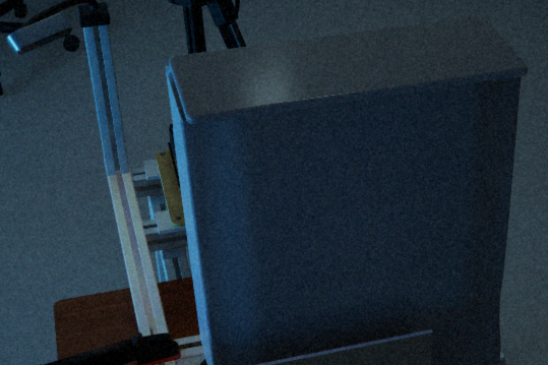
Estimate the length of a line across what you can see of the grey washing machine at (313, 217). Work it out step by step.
Real size: about 39.0 cm
Endpoints: (187, 234), (511, 191)
Apparent size = sqrt((511 - 187)^2 + (234 - 191)^2) = 327 px
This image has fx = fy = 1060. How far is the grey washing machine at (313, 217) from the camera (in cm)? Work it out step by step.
Depth = focal length * real size / apparent size = 1060 * 39.0 / 327 = 126.4 cm
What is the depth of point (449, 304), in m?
1.355
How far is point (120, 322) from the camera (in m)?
1.557
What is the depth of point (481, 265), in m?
1.337
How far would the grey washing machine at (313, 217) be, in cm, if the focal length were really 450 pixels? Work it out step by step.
Depth = focal length * real size / apparent size = 450 * 39.0 / 327 = 53.7 cm
